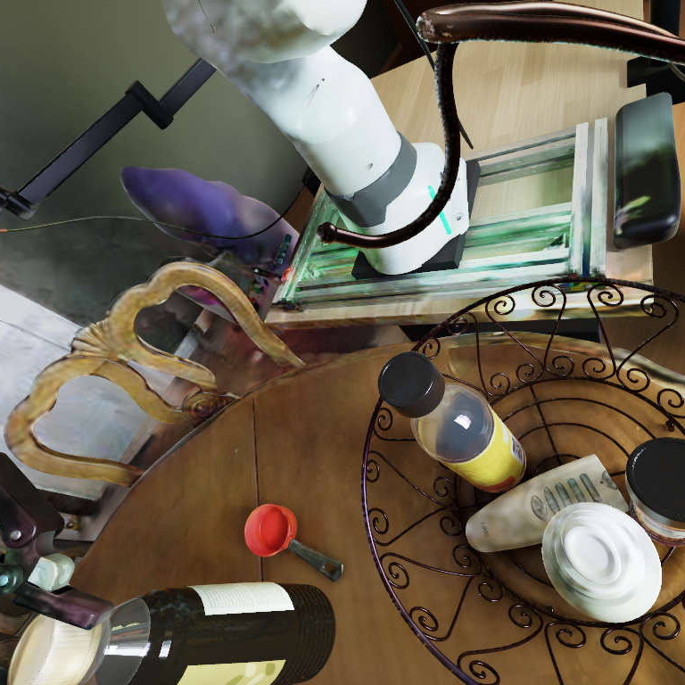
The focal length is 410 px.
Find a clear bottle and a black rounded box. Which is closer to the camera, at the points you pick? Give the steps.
Clear bottle: at (479, 454), depth ≈ 29.9 cm
Black rounded box: at (642, 210), depth ≈ 46.2 cm
Comparison: 29.9 < 46.2
Closer to the camera: clear bottle
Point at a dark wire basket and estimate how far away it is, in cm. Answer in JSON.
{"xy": [499, 19], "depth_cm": 7.8}
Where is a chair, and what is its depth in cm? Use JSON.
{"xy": [119, 340], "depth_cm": 69.1}
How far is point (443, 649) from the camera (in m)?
0.357
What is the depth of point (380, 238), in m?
0.120
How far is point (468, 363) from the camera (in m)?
0.486
